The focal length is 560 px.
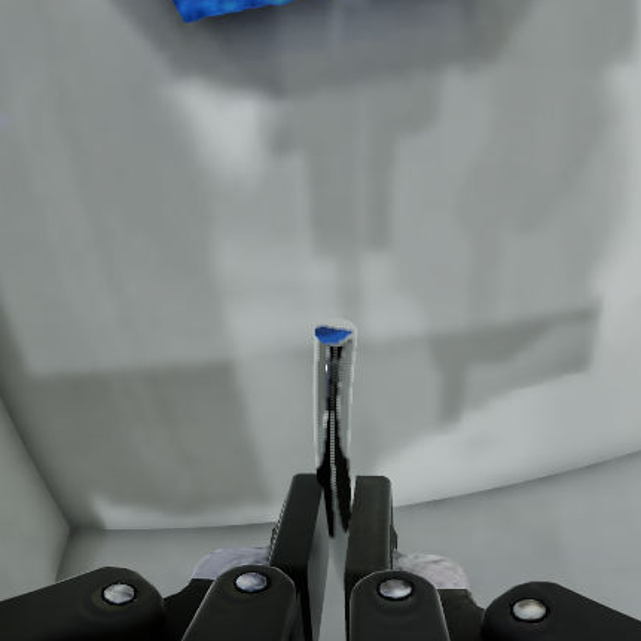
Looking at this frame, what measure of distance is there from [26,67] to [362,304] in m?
0.111

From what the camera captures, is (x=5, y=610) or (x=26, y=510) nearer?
(x=5, y=610)

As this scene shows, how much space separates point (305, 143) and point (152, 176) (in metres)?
0.040

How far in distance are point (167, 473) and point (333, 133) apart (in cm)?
12.6

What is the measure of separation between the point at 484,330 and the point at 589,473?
0.086 metres

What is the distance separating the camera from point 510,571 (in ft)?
0.547

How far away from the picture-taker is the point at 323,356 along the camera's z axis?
0.283 ft

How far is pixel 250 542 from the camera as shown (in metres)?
0.193

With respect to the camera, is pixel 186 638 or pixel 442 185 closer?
pixel 186 638

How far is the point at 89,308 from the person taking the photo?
0.502ft

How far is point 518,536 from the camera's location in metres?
0.179

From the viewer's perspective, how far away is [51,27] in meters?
0.114

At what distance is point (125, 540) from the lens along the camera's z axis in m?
0.196

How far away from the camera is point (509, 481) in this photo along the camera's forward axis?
199 millimetres

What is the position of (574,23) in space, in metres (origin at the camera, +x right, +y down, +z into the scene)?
(0.065, -0.075, 0.119)

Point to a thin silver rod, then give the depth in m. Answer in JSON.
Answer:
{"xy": [327, 443], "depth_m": 0.098}

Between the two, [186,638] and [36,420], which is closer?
[186,638]

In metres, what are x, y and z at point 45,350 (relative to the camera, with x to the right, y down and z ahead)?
(-0.085, 0.011, 0.159)
